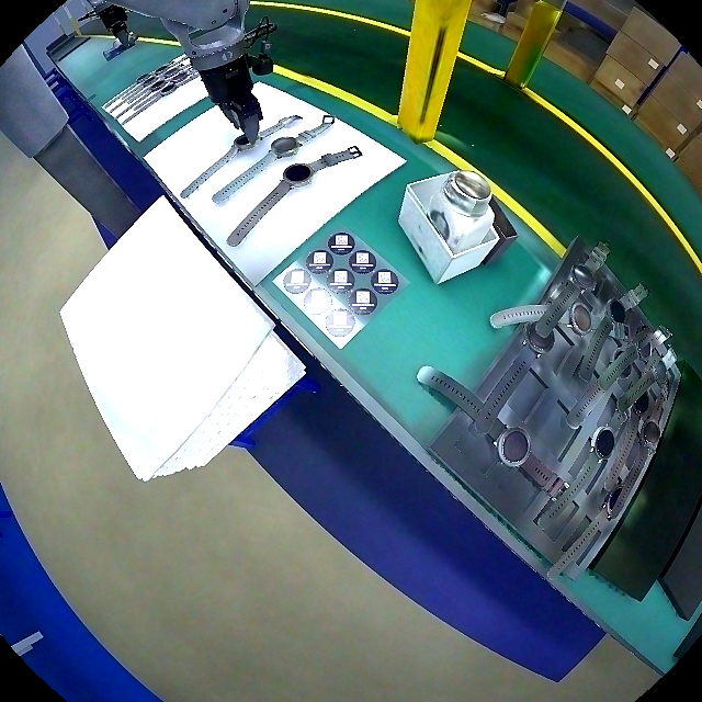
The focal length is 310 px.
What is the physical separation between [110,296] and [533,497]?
72.7 centimetres

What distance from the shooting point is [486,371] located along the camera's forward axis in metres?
0.354

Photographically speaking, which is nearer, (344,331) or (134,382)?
(344,331)

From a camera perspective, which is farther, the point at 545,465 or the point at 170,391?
the point at 170,391

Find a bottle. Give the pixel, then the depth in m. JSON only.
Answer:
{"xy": [460, 210], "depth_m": 0.276}

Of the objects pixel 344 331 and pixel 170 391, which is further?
pixel 170 391

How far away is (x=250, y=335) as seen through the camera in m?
0.425

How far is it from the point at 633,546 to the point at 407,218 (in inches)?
24.18

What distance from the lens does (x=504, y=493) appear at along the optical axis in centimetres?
31.4

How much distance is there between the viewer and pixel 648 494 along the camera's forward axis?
29.3 cm

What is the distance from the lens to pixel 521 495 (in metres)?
0.313

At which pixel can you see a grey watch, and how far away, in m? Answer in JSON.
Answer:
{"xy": [242, 139], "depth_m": 0.421}

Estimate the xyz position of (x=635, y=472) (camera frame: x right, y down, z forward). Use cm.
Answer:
(42.2, 18.0, 29.8)

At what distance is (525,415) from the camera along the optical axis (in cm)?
33.4

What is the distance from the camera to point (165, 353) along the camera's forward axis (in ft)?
1.369

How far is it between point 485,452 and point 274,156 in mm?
516

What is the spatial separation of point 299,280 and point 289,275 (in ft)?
0.052

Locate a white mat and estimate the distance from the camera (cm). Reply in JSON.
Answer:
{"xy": [257, 252], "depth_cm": 38.6}

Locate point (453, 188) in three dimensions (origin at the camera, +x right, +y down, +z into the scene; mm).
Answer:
(98, -156, 259)

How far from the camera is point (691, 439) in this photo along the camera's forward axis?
0.305m
